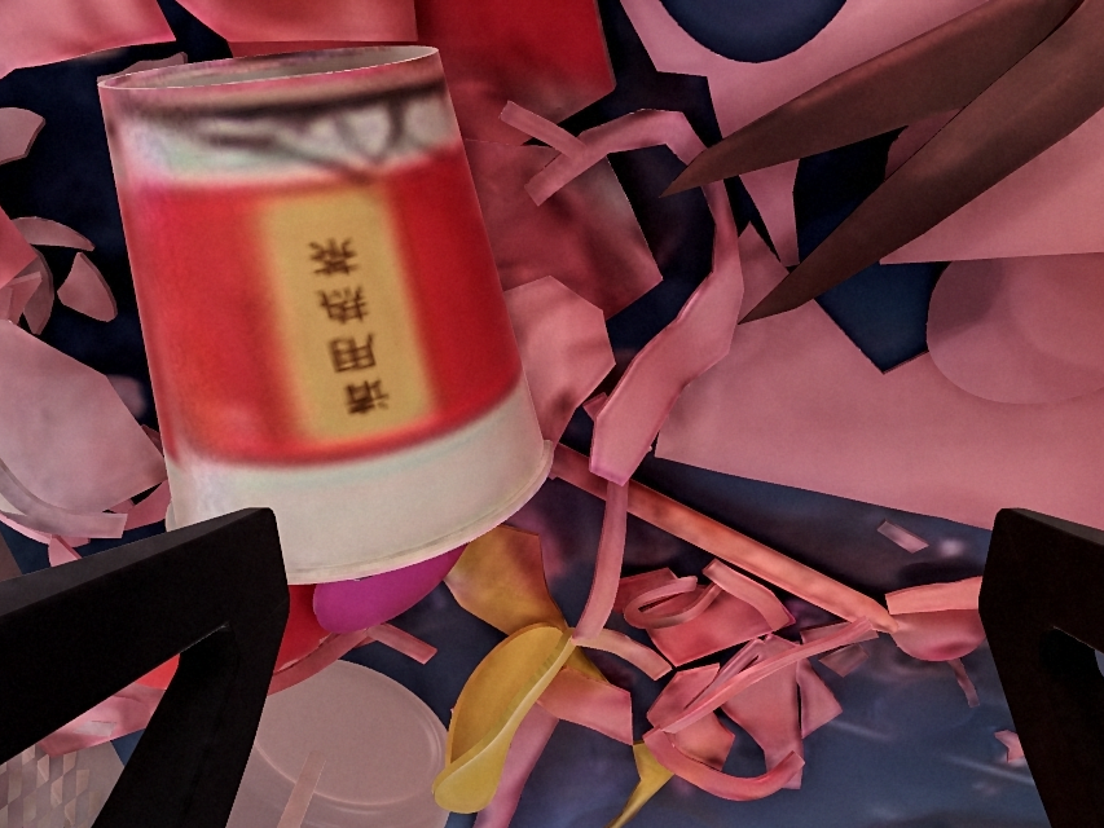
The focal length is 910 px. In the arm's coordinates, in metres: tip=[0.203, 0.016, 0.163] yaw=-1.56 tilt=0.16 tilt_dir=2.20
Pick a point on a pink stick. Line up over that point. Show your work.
Pink stick: pixel (718, 537)
Where the gripper would land: (690, 232)
Gap right in the image ≈ 0.012 m
Gap up in the image ≈ -0.079 m
Image right, in the arm's axes = (cos(yaw), sin(yaw)) = (cos(-1.56), sin(-1.56)) = (0.011, -1.000)
Image up, in the arm's axes = (-sin(yaw), cos(yaw)) = (1.000, 0.011)
Move = gap right · image right + gap up · image up = 0.012 · (0.011, -1.000) + (-0.079) · (1.000, 0.011) = (-0.079, -0.013) m
New position = tip + move = (0.203, 0.016) + (-0.079, -0.013) = (0.124, 0.003) m
Distance to move = √((-0.079)² + (-0.013)²) = 0.080 m
Lined up before moving (within 0.02 m)? 0.080 ≥ 0.02, so no
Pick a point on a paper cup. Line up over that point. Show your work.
Paper cup: pixel (229, 184)
Where the gripper would land: (690, 232)
Gap right in the image ≈ -0.066 m
Gap up in the image ≈ 0.029 m
Image right, in the arm's axes = (cos(yaw), sin(yaw)) = (cos(-1.56), sin(-1.56)) = (0.011, -1.000)
Image up, in the arm's axes = (-sin(yaw), cos(yaw)) = (1.000, 0.011)
Move = gap right · image right + gap up · image up = -0.066 · (0.011, -1.000) + 0.029 · (1.000, 0.011) = (0.028, 0.066) m
New position = tip + move = (0.203, 0.016) + (0.028, 0.066) = (0.231, 0.082) m
Distance to move = √(0.028² + 0.066²) = 0.072 m
Lined up before moving (within 0.02 m)? 0.072 ≥ 0.02, so no
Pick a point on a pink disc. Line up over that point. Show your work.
Pink disc: pixel (977, 315)
Where the gripper would land: (690, 232)
Gap right in the image ≈ 0.064 m
Gap up in the image ≈ -0.015 m
Image right, in the arm's axes = (cos(yaw), sin(yaw)) = (cos(-1.56), sin(-1.56)) = (0.011, -1.000)
Image up, in the arm's axes = (-sin(yaw), cos(yaw)) = (1.000, 0.011)
Move = gap right · image right + gap up · image up = 0.064 · (0.011, -1.000) + (-0.015) · (1.000, 0.011) = (-0.014, -0.064) m
New position = tip + move = (0.203, 0.016) + (-0.014, -0.064) = (0.189, -0.048) m
Distance to move = √((-0.014)² + (-0.064)²) = 0.066 m
Lined up before moving (within 0.02 m)? 0.066 ≥ 0.02, so no
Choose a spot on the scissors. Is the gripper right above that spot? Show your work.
Scissors: pixel (1067, 66)
Where the gripper would land: (690, 232)
Gap right in the image ≈ 0.066 m
Gap up in the image ≈ 0.039 m
Image right, in the arm's axes = (cos(yaw), sin(yaw)) = (cos(-1.56), sin(-1.56)) = (0.011, -1.000)
Image up, in the arm's axes = (-sin(yaw), cos(yaw)) = (1.000, 0.011)
Move = gap right · image right + gap up · image up = 0.066 · (0.011, -1.000) + 0.039 · (1.000, 0.011) = (0.040, -0.066) m
New position = tip + move = (0.203, 0.016) + (0.040, -0.066) = (0.243, -0.050) m
Distance to move = √(0.040² + (-0.066)²) = 0.077 m
Lined up (within 0.02 m)? 0.077 ≥ 0.02, so no
